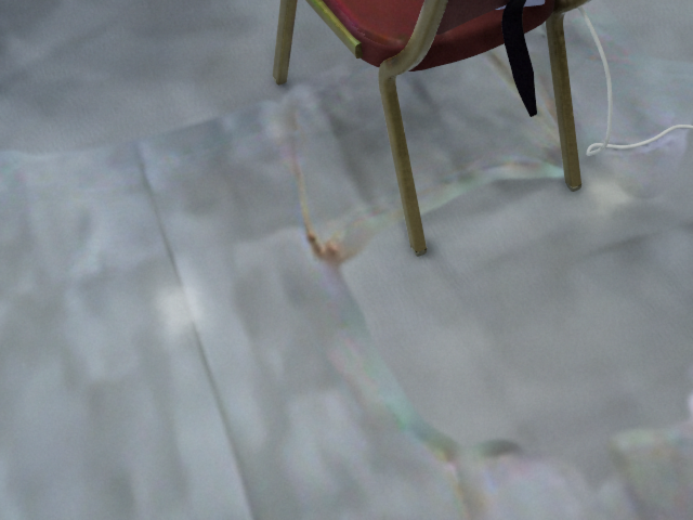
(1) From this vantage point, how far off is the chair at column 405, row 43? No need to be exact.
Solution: 2.3 meters
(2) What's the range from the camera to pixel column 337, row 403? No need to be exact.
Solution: 2.4 meters
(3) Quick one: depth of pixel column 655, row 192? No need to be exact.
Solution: 2.7 meters
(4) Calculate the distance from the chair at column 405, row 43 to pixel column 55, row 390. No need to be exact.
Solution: 0.8 meters
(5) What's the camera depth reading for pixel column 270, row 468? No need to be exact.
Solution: 2.3 meters
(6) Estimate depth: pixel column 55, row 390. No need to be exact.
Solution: 2.4 meters
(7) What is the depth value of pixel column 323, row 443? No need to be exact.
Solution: 2.3 meters
